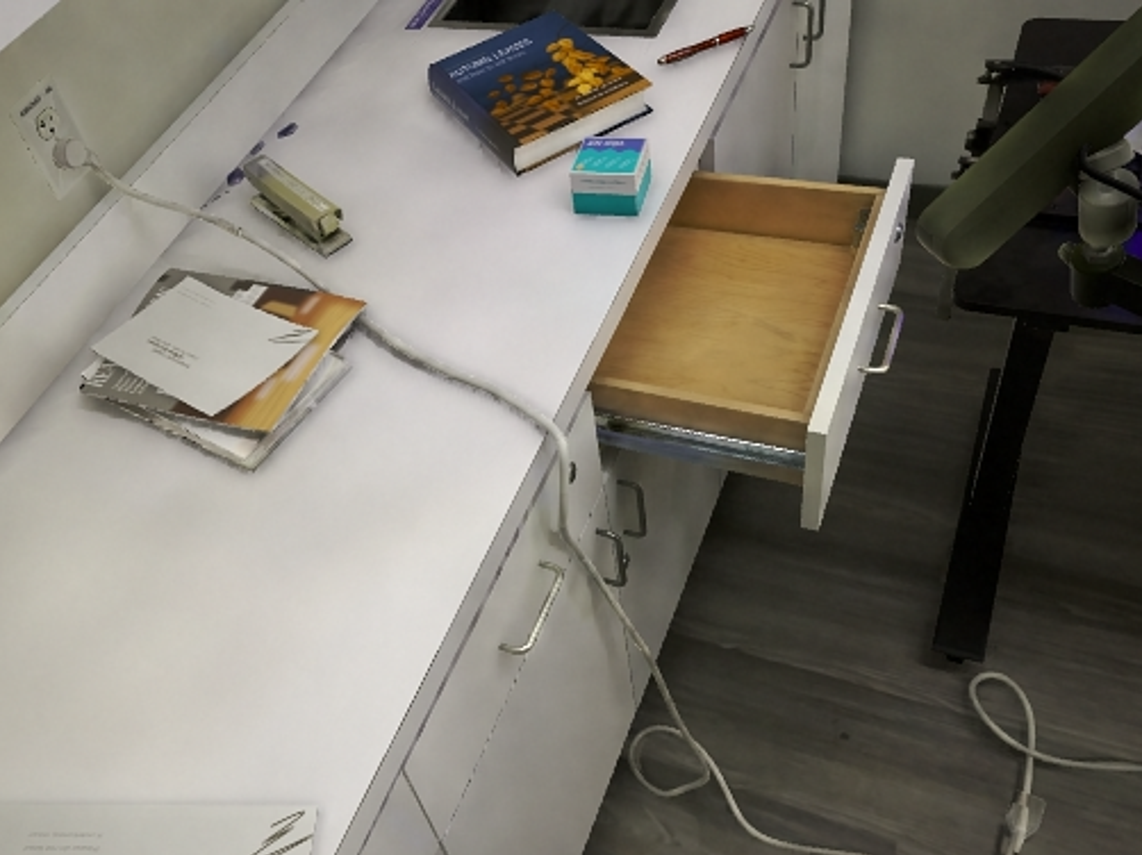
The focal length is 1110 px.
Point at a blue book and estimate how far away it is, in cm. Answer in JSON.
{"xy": [490, 82], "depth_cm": 141.0}
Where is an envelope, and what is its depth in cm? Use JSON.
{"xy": [171, 346], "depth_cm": 122.1}
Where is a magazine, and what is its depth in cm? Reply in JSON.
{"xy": [324, 308], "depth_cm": 122.0}
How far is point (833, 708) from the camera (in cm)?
173.7
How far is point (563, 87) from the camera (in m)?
1.371
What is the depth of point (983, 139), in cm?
149.6
